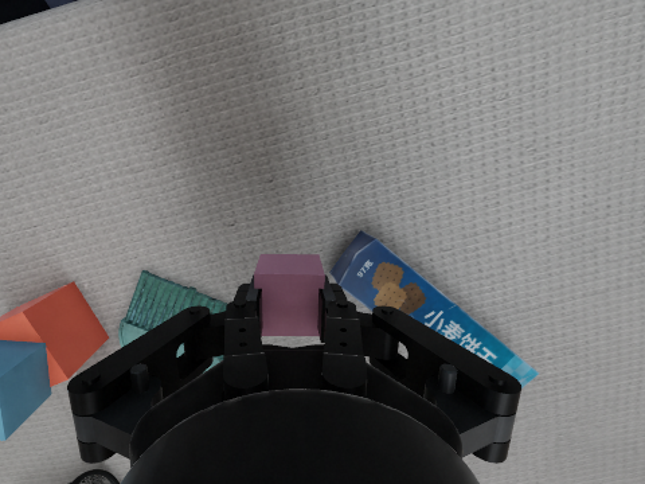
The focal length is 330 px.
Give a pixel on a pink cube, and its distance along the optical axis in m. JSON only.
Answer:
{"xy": [288, 280], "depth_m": 0.165}

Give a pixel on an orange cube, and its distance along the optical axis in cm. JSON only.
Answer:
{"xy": [46, 317], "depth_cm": 26.4}

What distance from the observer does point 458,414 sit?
100mm

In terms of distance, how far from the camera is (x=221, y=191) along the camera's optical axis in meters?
0.307

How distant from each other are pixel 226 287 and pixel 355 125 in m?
0.198

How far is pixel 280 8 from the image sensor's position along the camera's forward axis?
277 millimetres

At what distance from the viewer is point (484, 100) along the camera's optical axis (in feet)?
1.038

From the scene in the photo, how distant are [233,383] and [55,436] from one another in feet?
1.420

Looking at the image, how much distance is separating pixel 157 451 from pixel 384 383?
6.7 cm

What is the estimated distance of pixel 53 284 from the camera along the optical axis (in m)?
0.309

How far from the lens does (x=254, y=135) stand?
0.981ft

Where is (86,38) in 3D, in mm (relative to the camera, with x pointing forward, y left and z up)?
(263, 201, 173)

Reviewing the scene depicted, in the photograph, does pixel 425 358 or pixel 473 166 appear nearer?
pixel 425 358

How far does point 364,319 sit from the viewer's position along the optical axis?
0.484 feet

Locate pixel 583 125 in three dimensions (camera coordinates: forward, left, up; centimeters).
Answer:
(33.3, -23.2, 10.5)

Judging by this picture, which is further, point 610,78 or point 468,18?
point 610,78

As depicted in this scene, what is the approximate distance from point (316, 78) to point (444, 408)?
10.78 inches

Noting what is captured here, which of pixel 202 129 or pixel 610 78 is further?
pixel 610 78

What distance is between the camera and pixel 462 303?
1.196 feet
